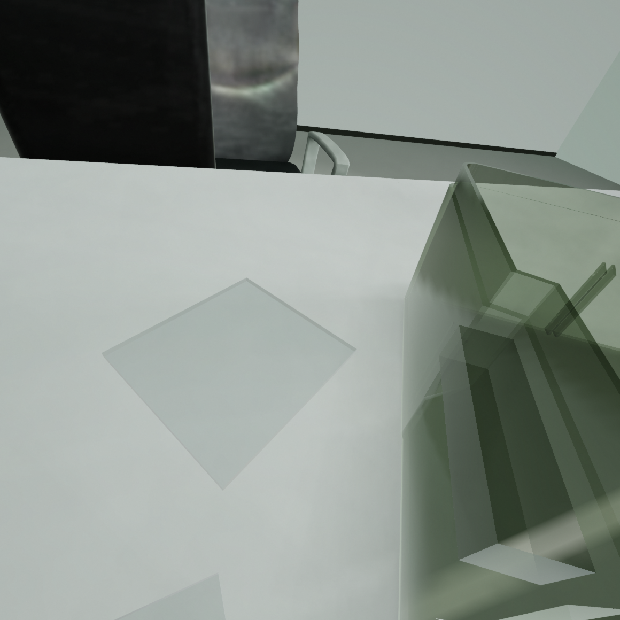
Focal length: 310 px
How far is the spot at pixel <320, 456> from me, looking through this camera?
Approximately 2.8 inches
Looking at this photo, would you say the spot at pixel <59, 39> is nearer to the camera than the short clear divider @ <242, 374>? Reply YES or NO.
NO
Distance of the spot at pixel <142, 448> from the lens?
Approximately 2.7 inches
How far away from the viewer does the spot at pixel <280, 480> sit?
Approximately 2.7 inches
How far back from the lens is the spot at pixel <326, 248>?
Approximately 5.5 inches
Any idea how far the short clear divider @ <242, 374> is from the spot at pixel <333, 252>?
Approximately 3.0 inches
